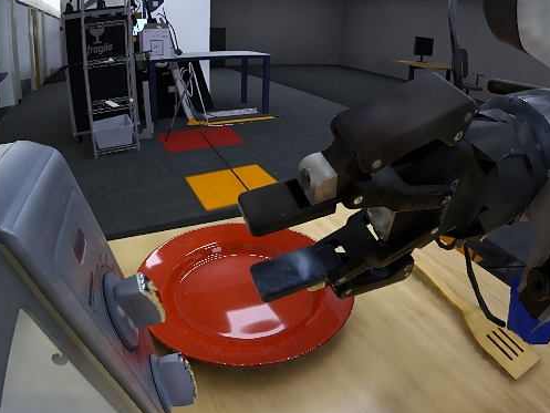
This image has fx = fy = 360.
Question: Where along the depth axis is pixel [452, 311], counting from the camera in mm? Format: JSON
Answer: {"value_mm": 395}

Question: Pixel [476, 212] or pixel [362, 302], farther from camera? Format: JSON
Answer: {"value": "pixel [362, 302]"}

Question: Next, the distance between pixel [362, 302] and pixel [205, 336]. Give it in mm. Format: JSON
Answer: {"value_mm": 187}

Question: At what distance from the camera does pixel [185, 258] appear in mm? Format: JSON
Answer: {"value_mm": 459}

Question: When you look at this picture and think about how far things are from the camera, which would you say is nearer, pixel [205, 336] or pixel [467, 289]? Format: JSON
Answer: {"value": "pixel [205, 336]"}

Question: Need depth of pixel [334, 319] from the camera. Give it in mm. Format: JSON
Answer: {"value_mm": 360}

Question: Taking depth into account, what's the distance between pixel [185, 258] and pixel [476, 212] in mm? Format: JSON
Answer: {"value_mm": 366}

